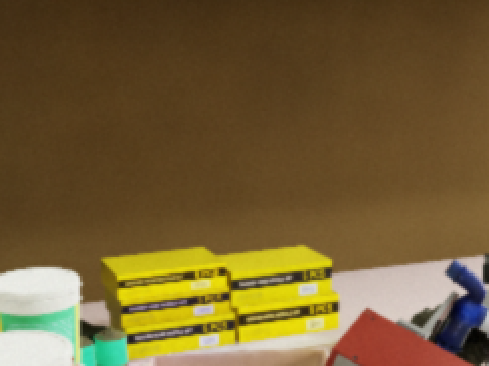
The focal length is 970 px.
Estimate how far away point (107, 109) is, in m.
1.89
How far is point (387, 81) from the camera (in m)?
2.06
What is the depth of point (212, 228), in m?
2.03
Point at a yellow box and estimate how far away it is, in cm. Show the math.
Pixel: (151, 310)
Edges: (104, 306), (228, 306)
Size in pixels = 228 − 104 = 124 px
Physical size ≈ 22.1 cm
Depth = focal length × physical size ÷ size in pixels = 970 × 22.1 ÷ 124 = 172.9 cm
